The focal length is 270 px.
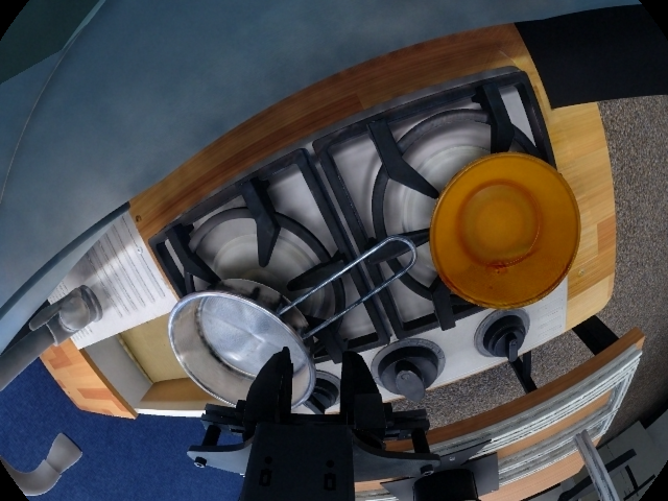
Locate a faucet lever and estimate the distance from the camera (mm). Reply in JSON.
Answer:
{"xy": [77, 315], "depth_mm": 181}

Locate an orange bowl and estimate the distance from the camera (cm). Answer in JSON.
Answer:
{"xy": [475, 233], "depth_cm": 13.6}

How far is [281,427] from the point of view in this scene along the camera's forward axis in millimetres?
65

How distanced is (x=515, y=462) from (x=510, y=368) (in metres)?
0.753

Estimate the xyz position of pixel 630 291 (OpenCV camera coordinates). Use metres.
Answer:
(1.311, 0.182, 0.670)

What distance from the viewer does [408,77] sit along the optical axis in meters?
0.135

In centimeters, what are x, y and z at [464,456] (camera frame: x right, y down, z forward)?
(15.4, 24.2, 22.8)

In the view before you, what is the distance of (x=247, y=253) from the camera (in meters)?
0.166

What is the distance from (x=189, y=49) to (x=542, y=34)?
19.2 cm

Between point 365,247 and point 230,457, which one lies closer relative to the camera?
point 230,457

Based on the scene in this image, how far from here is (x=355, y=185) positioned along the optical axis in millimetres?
151

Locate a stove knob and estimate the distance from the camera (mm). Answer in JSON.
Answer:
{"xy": [496, 341], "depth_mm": 162}

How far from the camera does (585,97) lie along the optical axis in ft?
0.292

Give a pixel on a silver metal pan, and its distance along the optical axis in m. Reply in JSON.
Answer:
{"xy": [223, 336], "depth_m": 0.174}

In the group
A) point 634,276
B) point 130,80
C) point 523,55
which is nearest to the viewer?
point 130,80

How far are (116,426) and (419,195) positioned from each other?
3.312 feet

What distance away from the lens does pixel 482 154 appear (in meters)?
0.131

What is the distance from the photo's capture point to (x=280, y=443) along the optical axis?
2.37 inches

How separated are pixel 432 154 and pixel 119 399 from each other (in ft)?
1.865

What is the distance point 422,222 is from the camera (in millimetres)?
148

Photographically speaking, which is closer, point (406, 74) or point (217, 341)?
point (406, 74)
